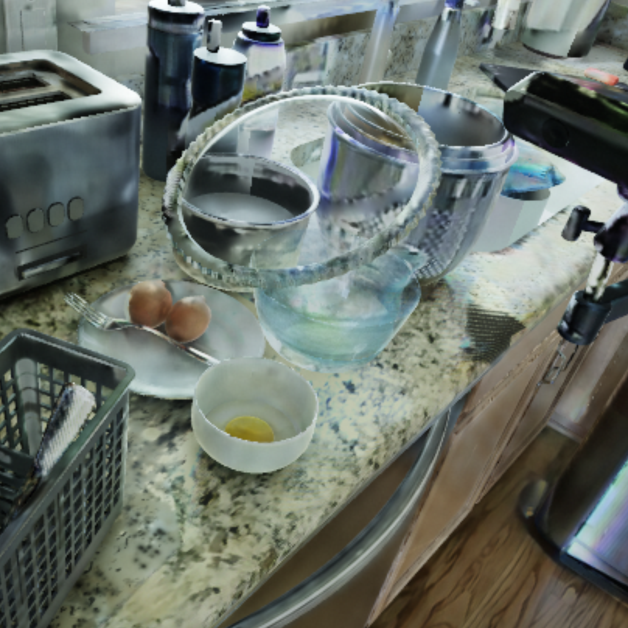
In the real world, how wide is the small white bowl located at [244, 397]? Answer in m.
It measures about 0.104 m.

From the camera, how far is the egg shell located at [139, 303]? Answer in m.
It's 0.695 m away.

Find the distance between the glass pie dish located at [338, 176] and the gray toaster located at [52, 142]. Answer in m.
Straight line: 0.275 m.

